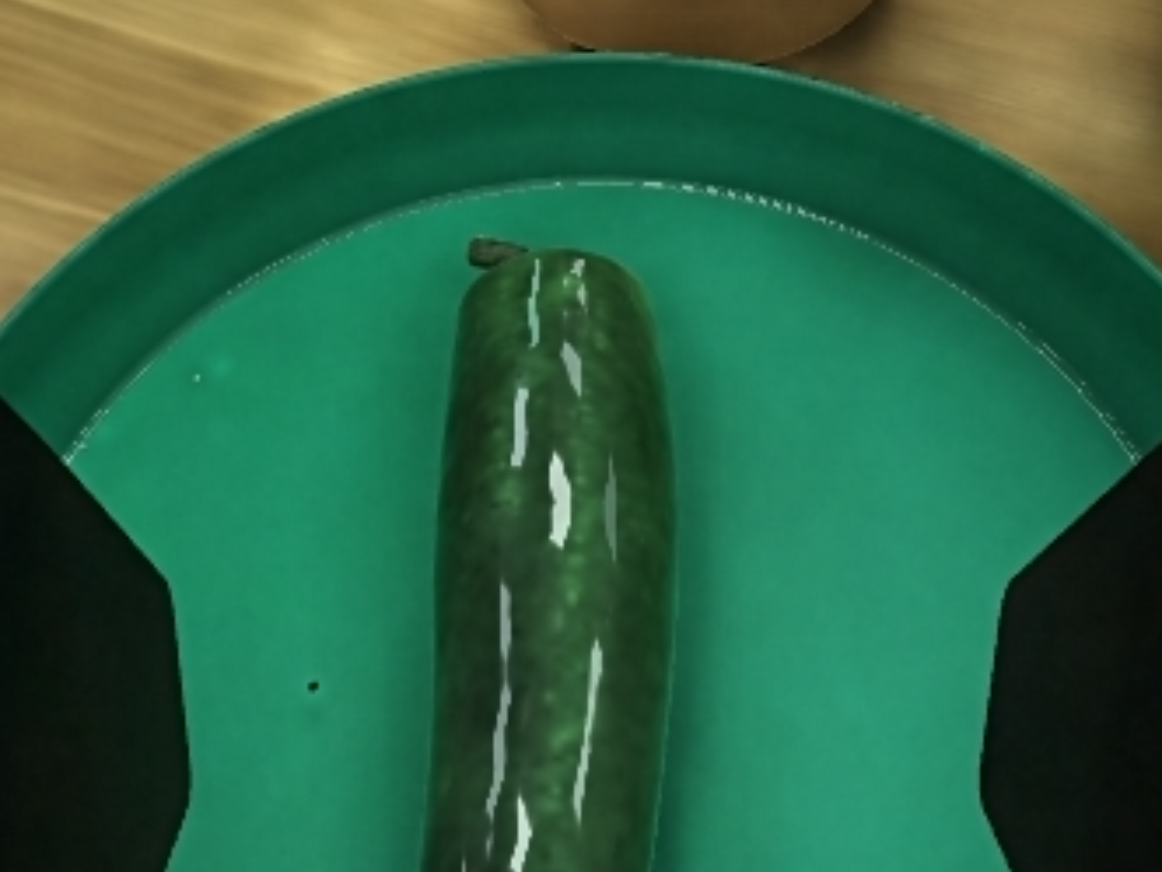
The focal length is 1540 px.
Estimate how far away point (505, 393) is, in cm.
19.4
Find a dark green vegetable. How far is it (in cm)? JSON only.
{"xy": [498, 807], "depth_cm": 16.9}
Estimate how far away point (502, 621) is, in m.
0.179
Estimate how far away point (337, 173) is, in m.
0.243
